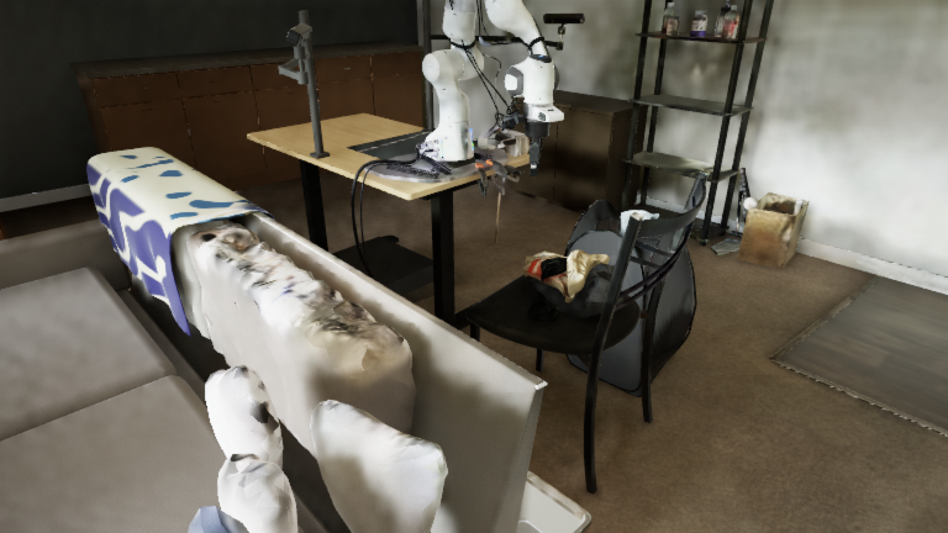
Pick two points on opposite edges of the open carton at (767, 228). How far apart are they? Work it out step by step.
Real span ≈ 31.6 cm
Opposite edges: (745, 223), (799, 236)
Span in pixels = √((799 − 745)² + (236 − 223)²) = 56 px
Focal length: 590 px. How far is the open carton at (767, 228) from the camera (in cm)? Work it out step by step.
Depth = focal length × real span ÷ span in pixels = 590 × 31.6 ÷ 56 = 332.9 cm
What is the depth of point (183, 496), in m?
1.20
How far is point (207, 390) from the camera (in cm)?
97.5
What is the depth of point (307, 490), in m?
1.45
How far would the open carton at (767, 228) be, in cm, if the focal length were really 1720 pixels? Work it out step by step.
Depth = focal length × real span ÷ span in pixels = 1720 × 31.6 ÷ 56 = 970.6 cm
